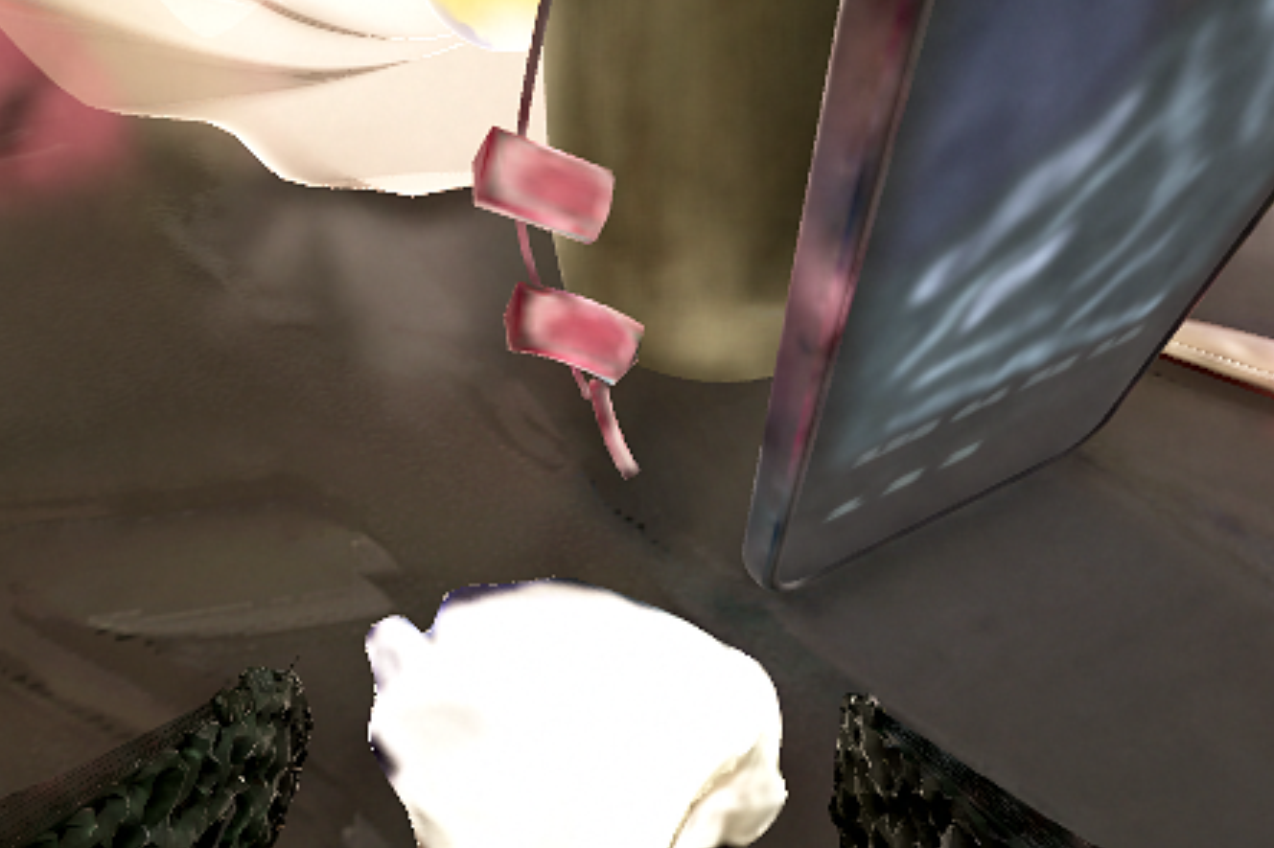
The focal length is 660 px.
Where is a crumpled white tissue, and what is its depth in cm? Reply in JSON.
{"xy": [562, 688], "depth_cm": 9.2}
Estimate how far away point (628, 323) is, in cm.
10.6
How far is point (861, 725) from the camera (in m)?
0.089
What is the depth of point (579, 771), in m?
0.083
